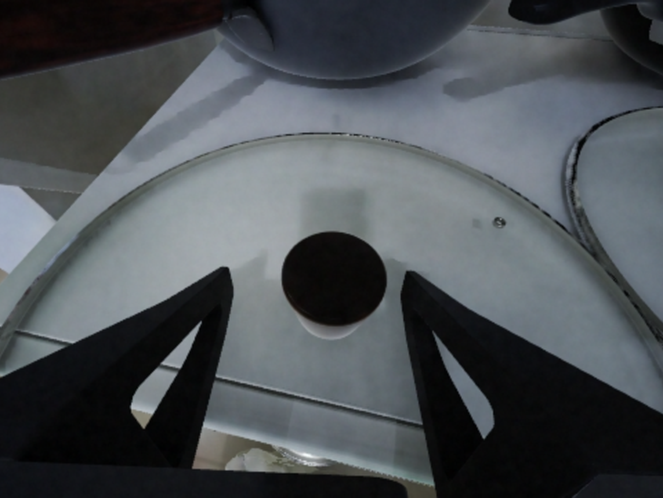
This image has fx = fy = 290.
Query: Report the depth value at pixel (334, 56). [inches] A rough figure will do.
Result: Close to 9in.
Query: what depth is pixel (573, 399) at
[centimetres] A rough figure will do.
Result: Approximately 5cm.
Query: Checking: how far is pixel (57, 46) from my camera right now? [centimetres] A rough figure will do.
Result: Pixel (57, 46) sits about 12cm away.
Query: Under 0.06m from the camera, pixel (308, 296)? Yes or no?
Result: No.
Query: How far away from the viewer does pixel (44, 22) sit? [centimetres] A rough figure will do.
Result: Depth: 11cm.
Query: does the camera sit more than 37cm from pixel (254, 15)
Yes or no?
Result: No.
